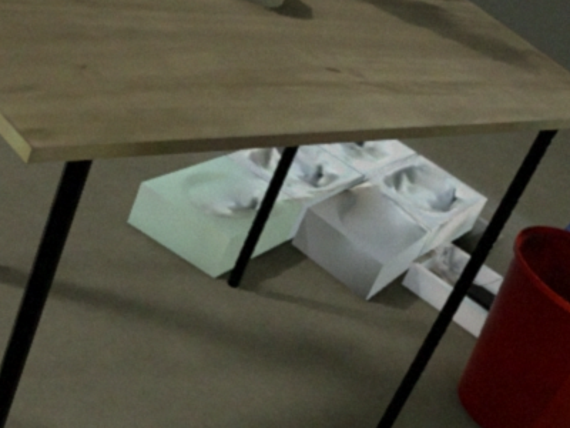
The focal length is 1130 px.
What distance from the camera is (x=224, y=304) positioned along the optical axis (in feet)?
7.441

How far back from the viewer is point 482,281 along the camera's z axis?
269.4cm

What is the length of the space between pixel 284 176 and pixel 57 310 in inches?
19.80

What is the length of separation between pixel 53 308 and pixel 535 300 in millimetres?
887

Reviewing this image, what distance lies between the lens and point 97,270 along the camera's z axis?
220.6cm

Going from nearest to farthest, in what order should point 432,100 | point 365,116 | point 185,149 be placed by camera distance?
point 185,149 < point 365,116 < point 432,100

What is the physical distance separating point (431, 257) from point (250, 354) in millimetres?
647

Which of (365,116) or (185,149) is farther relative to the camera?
(365,116)

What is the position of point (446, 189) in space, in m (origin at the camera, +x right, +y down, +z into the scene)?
(0.423, -0.065, 2.936)

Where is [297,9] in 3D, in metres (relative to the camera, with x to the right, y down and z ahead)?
(0.017, -0.291, 1.608)

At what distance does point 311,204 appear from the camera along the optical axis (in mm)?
2573

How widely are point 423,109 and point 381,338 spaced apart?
99.5 cm

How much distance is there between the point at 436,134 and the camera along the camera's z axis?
1.445m

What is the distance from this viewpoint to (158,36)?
133.9 cm

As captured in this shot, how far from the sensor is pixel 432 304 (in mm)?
2573

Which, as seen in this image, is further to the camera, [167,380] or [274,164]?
[274,164]

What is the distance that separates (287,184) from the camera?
2580mm
